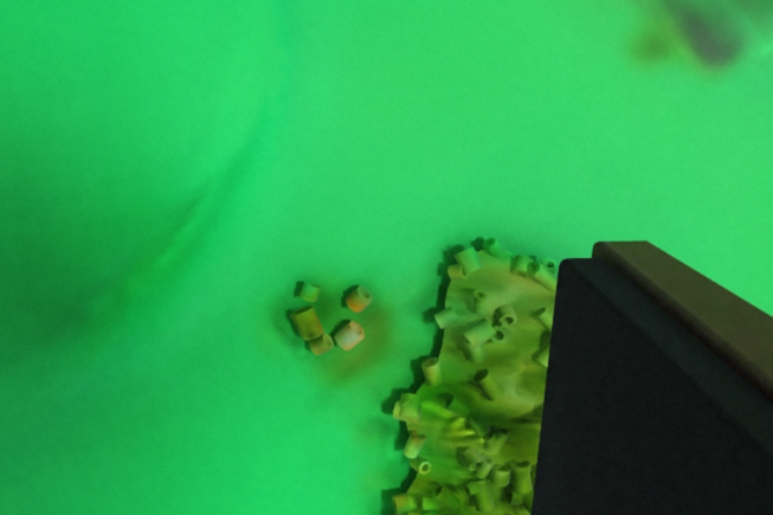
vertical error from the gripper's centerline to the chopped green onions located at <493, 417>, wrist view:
down: 70 mm
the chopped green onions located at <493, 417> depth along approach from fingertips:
119 mm
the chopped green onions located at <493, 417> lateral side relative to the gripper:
right
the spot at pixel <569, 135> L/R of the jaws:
right
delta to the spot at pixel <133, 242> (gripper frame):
left: 27 mm, then down: 29 mm, then forward: 135 mm
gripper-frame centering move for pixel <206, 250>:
left: 10 mm, then down: 31 mm
